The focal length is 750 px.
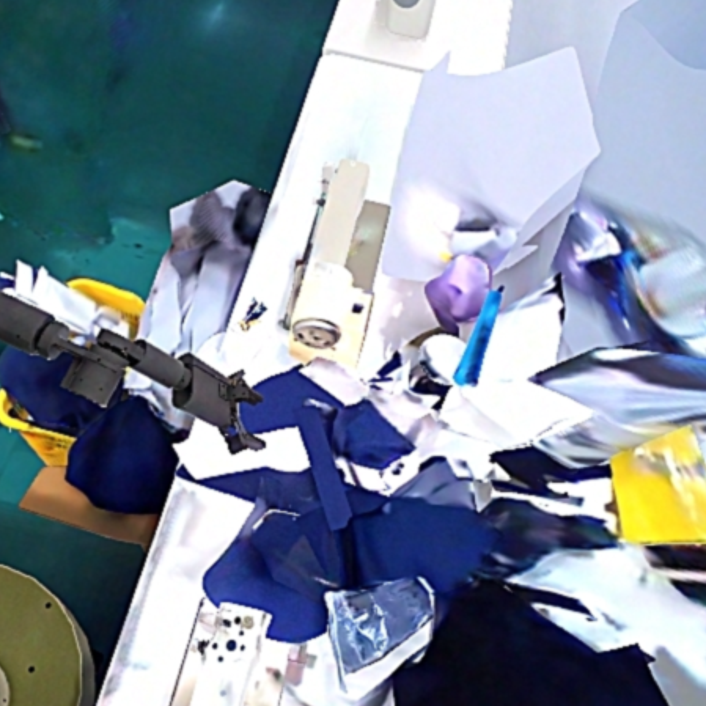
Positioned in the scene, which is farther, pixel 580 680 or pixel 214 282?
pixel 214 282

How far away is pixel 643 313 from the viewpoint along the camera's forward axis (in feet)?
5.518

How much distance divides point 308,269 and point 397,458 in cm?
42.6

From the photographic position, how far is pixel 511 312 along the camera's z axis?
5.423 ft

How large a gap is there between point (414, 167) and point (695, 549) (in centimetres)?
107.9

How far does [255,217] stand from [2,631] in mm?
1146

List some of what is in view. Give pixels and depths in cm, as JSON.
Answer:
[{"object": "yellow packet", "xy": [661, 510], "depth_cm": 151.9}]

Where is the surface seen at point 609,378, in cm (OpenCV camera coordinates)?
(51.4, 4.9, 152.0)

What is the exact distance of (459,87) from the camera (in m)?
2.024

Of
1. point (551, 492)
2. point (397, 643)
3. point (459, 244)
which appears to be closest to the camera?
point (397, 643)

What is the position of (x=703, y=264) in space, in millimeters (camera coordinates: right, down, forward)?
(797, -202, 1715)

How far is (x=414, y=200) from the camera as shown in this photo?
72.64 inches

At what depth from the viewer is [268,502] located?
4.878 ft

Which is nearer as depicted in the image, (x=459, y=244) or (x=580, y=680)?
(x=580, y=680)

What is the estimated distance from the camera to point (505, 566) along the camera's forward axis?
1.471m

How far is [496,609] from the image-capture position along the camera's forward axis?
1425 millimetres

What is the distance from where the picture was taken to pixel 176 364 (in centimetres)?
115.4

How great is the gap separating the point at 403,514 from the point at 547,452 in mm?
341
